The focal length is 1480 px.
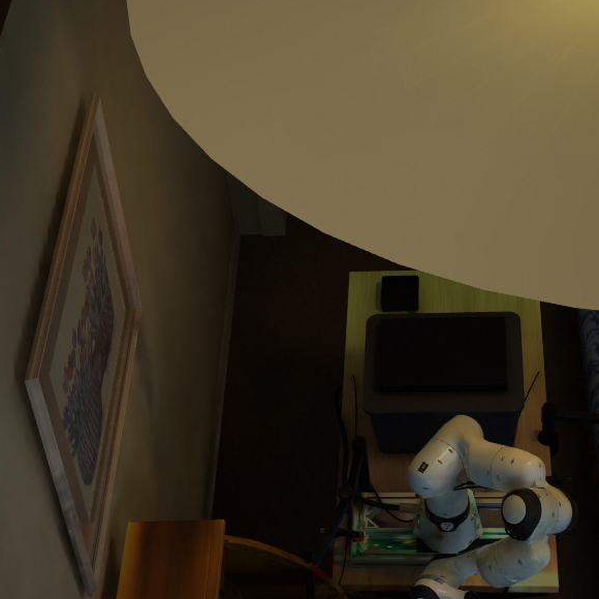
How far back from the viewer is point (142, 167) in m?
4.253

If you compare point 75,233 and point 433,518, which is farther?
point 433,518

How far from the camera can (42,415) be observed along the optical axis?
2.963m

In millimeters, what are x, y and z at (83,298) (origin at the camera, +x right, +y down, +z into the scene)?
(-496, -1, 3394)

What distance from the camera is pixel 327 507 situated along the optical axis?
5.152 meters

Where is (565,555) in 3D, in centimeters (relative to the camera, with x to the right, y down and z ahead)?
(88.1, 84.7, 492.5)

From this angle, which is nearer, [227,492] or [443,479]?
[443,479]

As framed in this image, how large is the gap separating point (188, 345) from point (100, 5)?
145.3cm

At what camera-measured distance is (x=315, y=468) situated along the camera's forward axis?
17.321 feet

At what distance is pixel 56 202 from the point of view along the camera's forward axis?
10.767ft

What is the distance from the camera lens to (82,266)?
3.391 m

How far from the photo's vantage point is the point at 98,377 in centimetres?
354.0

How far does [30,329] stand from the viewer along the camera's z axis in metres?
3.039

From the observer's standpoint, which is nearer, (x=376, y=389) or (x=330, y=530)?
(x=330, y=530)

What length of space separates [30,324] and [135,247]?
110.7cm

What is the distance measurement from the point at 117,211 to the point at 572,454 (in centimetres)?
216.9

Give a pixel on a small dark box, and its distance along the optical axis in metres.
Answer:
(392,289), 4.699 metres

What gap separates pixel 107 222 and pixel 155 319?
28.91 inches
